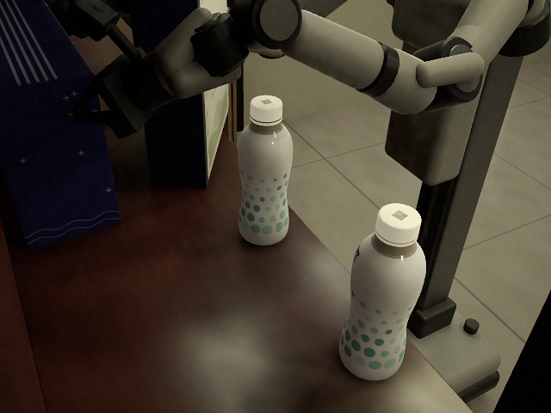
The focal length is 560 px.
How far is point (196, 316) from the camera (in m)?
0.67
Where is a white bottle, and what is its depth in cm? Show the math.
Position in the image: (374, 266)
Endpoints: (350, 301), (410, 314)
Size in pixels = sqrt((410 - 350)^2 + (314 - 301)^2) = 61 px
Real size: about 6.0 cm
Distance from the camera = focal length * real size / size in pixels = 560 * 6.0 / 61 = 55.1 cm
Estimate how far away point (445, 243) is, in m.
1.42
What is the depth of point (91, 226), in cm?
77.8
